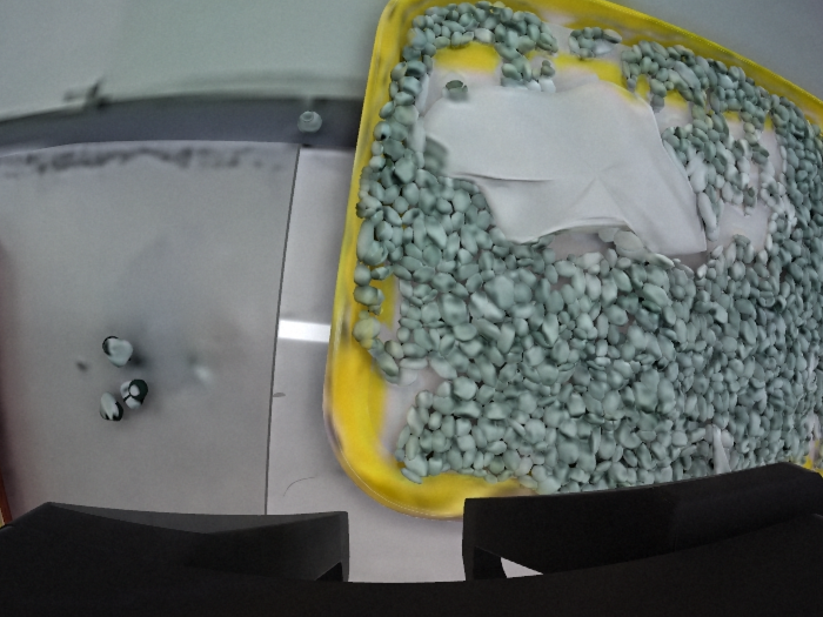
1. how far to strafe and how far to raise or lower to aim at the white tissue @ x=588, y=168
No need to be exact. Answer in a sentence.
Before approaching the white tissue @ x=588, y=168, the arm must first move 0.06m to the right and 0.10m up.
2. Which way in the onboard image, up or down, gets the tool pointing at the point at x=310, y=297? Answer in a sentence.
As shown by the wrist cam, the gripper reaches the point at x=310, y=297 in aim by moving up.
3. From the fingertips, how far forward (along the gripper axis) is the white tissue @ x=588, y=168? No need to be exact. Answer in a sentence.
The fingertips would draw even with the white tissue @ x=588, y=168 after a forward move of 0.04m.
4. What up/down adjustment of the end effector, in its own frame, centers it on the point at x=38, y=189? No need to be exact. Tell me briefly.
Move the gripper 0.11m up.
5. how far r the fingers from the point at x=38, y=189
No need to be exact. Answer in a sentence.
The Euclidean distance from the gripper fingertips to the point at x=38, y=189 is 0.20m.
